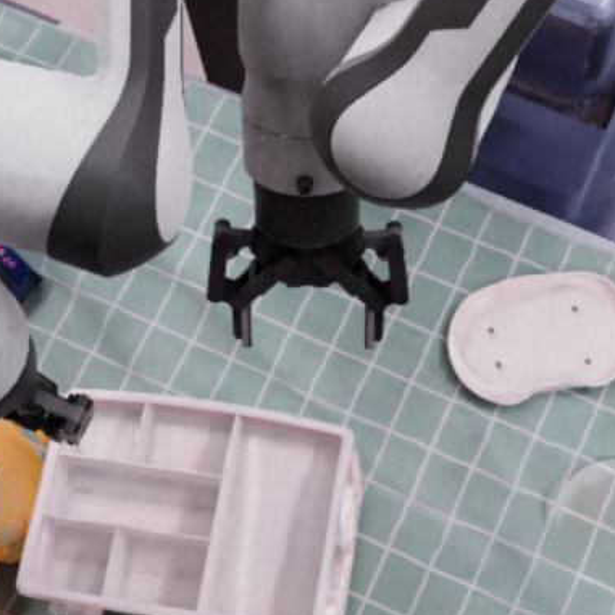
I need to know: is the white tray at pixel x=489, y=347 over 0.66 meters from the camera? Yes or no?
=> Yes
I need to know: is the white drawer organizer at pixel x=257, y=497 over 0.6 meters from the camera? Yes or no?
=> Yes
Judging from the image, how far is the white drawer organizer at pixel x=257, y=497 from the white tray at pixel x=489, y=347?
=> 0.31 meters
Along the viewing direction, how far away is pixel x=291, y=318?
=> 1.31 meters
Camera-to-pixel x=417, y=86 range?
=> 0.82 meters
